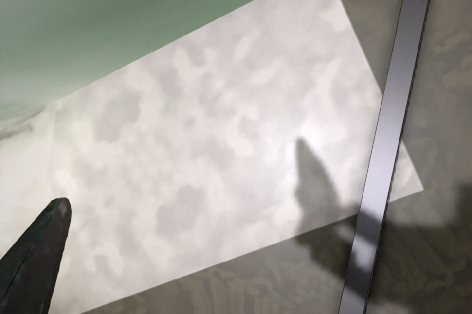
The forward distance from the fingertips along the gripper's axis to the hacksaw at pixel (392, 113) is 108 mm.
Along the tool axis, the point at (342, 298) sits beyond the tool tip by 44 mm.
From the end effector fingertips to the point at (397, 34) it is 161 mm.
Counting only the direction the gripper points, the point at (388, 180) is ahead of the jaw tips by 84 mm.
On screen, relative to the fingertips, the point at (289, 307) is lower.
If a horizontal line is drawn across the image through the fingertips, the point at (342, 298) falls below it.
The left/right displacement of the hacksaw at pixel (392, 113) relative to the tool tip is 71 mm to the right.
